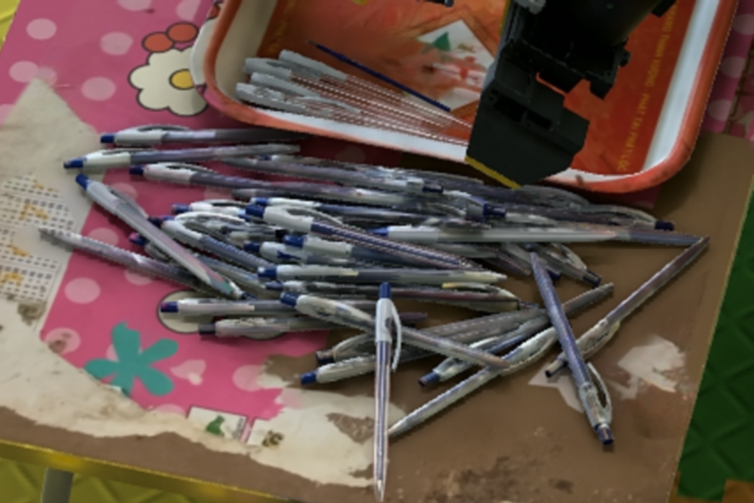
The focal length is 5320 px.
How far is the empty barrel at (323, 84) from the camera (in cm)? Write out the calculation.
Actual span ≈ 12.6 cm
Edges: (245, 61), (432, 118)
Apparent span = sqrt((432 - 245)^2 + (118 - 61)^2) = 195 px
Depth = focal length * actual span / apparent span = 5320 * 12.6 / 195 = 343.8 cm
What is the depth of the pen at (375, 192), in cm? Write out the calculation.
Actual span ≈ 14.7 cm
Edges: (272, 181), (506, 207)
Apparent span = sqrt((506 - 272)^2 + (207 - 181)^2) = 235 px
Depth = focal length * actual span / apparent span = 5320 * 14.7 / 235 = 332.8 cm
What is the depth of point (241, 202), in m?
3.287
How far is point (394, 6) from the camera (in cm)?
340.2
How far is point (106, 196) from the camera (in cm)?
328.3
